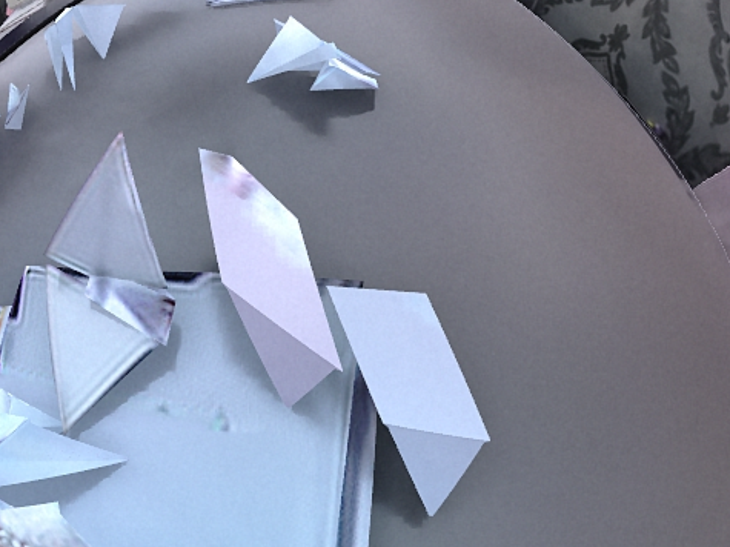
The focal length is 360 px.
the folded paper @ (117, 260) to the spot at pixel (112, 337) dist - 1.0 inches
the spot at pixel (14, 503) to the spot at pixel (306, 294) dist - 5.7 inches
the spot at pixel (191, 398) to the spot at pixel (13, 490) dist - 3.6 inches
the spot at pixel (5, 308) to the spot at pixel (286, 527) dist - 5.8 inches
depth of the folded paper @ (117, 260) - 3.6 inches
